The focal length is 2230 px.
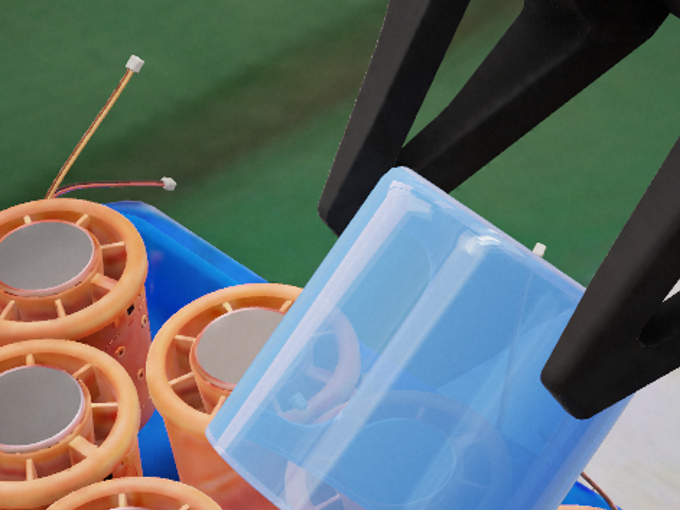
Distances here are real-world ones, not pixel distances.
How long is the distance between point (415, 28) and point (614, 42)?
5.3 centimetres

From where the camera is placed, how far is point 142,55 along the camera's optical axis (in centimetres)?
103.4

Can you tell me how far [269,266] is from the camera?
3.004 feet

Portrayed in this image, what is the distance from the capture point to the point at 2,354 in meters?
0.603

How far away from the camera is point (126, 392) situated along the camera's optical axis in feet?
1.927

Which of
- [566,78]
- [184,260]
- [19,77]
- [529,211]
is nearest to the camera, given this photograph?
[566,78]

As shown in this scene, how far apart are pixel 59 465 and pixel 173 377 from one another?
4.5 cm

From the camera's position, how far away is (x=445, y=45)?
1.224 ft

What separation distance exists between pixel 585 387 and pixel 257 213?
605 mm

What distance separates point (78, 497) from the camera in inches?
22.10

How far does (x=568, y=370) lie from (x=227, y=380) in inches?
10.05

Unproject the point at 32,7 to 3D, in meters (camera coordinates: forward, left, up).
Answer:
(1.071, 0.147, 0.118)

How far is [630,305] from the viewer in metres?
0.335

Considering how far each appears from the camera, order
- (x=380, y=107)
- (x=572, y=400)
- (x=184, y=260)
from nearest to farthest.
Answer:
(x=572, y=400), (x=380, y=107), (x=184, y=260)

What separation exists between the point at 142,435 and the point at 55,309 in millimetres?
54

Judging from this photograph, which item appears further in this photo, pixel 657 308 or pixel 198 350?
pixel 198 350

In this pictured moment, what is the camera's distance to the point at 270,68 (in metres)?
1.017

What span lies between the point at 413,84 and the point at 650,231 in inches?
2.31

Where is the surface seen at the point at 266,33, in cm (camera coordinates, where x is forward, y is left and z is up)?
(103.8, 3.4, 10.2)

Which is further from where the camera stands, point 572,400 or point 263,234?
point 263,234

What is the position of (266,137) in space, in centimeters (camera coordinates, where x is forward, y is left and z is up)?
(98.0, 3.2, 5.1)

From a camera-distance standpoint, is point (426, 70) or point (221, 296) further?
point (221, 296)

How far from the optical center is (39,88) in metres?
1.021
